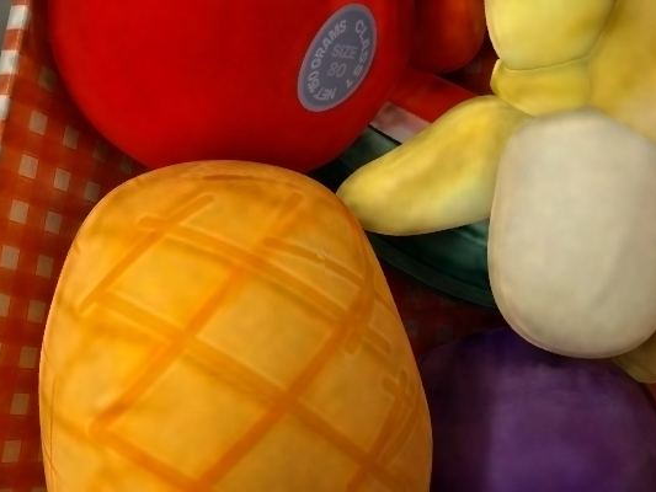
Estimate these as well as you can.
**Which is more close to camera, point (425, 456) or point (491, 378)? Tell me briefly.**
Point (425, 456) is closer.

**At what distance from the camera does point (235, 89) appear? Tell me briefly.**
About 16.6 cm.

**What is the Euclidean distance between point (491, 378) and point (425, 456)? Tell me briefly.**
About 4.5 cm.

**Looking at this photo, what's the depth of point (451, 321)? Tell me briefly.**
24.2 cm from the camera.

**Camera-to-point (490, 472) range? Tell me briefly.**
It's 17.2 cm away.

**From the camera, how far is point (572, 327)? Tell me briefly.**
The depth is 15.9 cm.

